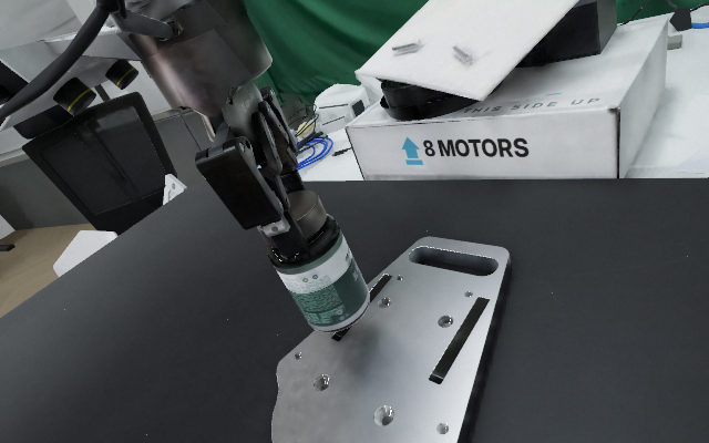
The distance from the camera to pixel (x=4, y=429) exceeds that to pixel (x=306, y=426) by 17 cm.
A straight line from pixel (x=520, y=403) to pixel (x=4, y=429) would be 59 cm long.
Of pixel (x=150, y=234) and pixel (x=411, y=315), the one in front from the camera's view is pixel (x=411, y=315).
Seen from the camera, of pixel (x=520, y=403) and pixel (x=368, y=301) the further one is pixel (x=368, y=301).
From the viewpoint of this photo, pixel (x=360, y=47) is 159 cm away.
